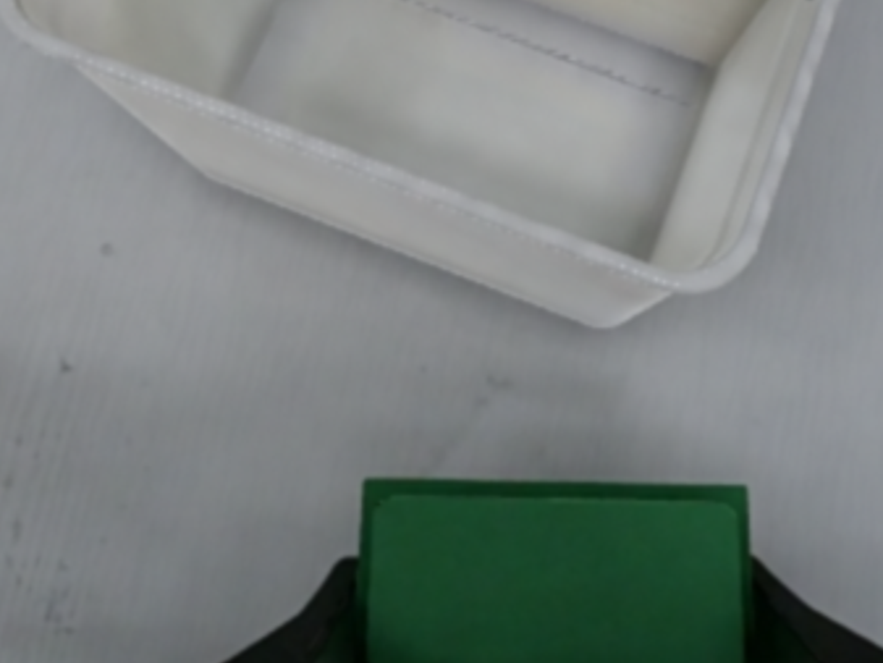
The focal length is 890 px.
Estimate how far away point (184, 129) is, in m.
0.188
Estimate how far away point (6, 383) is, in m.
0.234
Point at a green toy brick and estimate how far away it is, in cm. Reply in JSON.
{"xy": [601, 572], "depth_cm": 13.9}
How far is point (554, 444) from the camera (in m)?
0.236
